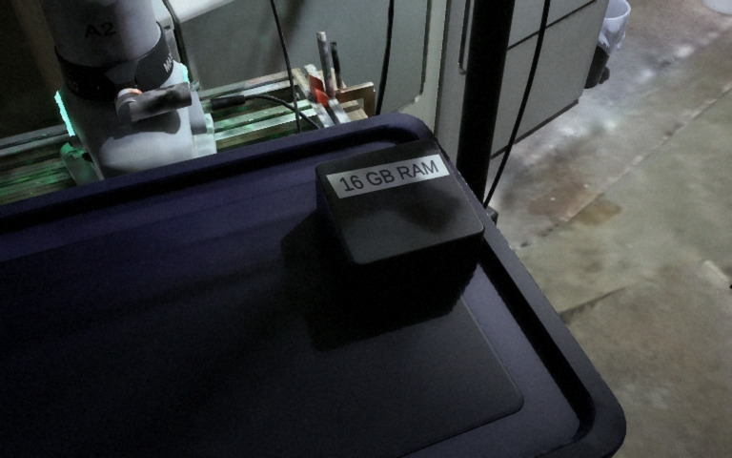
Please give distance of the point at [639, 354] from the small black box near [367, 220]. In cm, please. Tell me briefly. Straight line: 126.7 cm.
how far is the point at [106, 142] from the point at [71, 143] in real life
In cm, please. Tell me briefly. They're about 8.7 cm apart.
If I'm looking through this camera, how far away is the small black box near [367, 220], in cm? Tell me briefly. Estimated at 54.1 cm.
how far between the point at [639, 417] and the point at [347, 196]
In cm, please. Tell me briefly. About 119.7 cm, straight-line.
